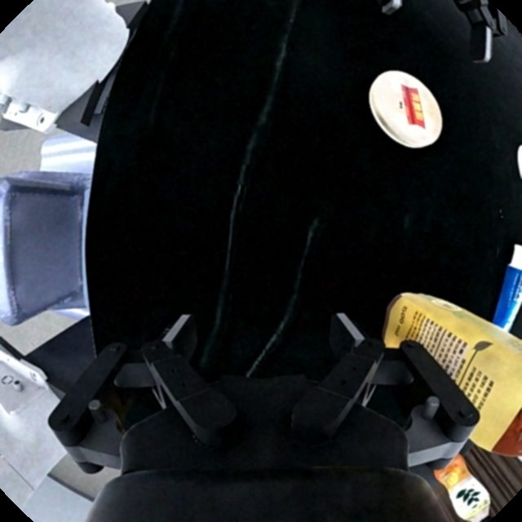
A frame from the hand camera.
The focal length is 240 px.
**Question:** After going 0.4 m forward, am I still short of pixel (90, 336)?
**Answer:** No.

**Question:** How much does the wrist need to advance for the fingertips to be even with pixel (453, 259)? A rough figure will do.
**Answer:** Roughly 5 cm.

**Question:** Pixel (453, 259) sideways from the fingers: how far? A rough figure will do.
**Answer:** Right 20 cm.

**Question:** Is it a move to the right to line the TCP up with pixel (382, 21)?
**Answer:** Yes.

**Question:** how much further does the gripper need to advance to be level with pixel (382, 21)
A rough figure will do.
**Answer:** Roughly 5 cm.

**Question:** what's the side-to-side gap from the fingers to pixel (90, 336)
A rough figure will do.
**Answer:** Left 34 cm.

